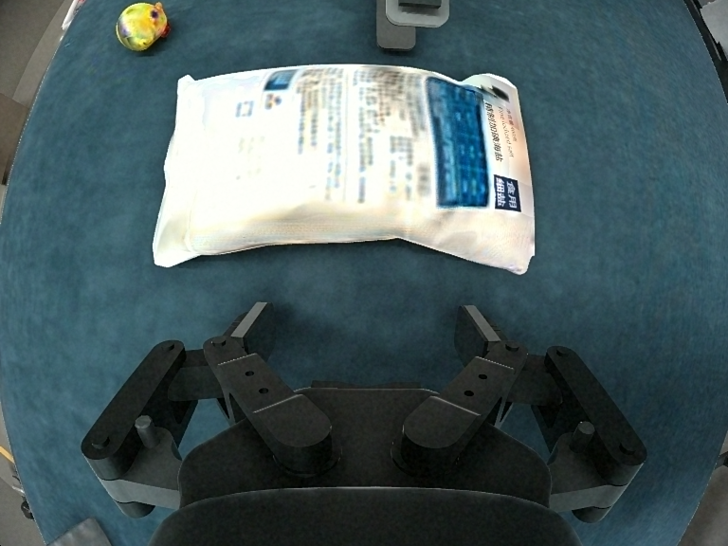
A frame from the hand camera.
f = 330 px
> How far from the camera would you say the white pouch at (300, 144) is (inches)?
4.7 inches
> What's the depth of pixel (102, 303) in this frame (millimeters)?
156 millimeters
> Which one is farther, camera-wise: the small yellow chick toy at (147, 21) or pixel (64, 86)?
pixel (64, 86)
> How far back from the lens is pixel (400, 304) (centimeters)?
16.0 centimeters
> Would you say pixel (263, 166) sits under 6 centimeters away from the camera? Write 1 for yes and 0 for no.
0
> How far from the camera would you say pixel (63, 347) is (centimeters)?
15.4 centimeters
